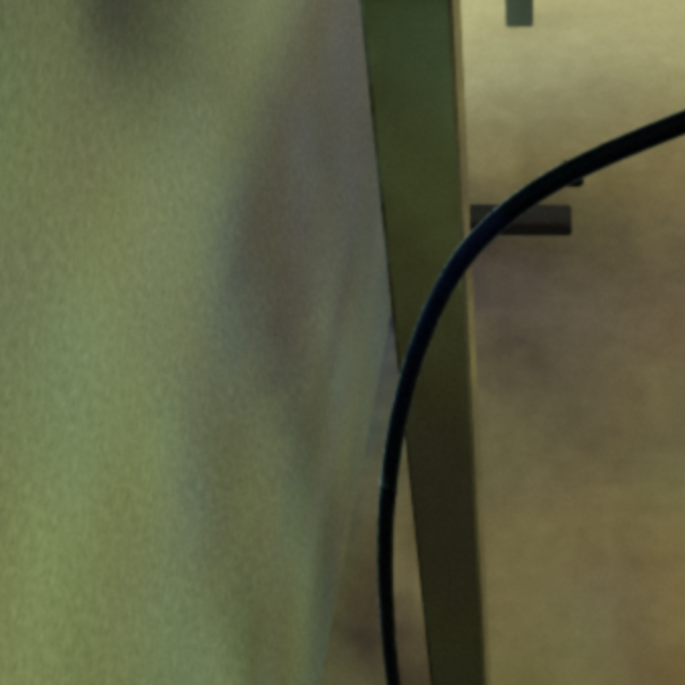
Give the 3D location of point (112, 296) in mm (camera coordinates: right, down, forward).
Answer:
(-115, -23, 602)

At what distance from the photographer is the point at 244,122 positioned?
826 mm

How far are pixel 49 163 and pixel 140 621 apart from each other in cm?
25.4

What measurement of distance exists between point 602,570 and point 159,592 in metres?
0.517

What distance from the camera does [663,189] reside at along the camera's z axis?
144.5 cm

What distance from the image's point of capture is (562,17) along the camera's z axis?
1.787m

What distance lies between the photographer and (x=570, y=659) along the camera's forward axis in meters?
0.988

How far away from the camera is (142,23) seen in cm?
61.4

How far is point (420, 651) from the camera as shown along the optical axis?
1010 millimetres

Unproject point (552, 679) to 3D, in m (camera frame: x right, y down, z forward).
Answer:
(0.171, 0.274, 0.977)

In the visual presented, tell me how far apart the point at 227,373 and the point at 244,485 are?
0.243 ft

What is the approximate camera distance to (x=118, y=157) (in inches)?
23.56

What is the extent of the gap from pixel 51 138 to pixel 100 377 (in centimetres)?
13.2

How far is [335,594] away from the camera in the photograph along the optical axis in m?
1.052

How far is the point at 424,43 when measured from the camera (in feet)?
1.700

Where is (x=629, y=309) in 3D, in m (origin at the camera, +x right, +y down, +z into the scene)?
(0.313, -0.037, 1.294)
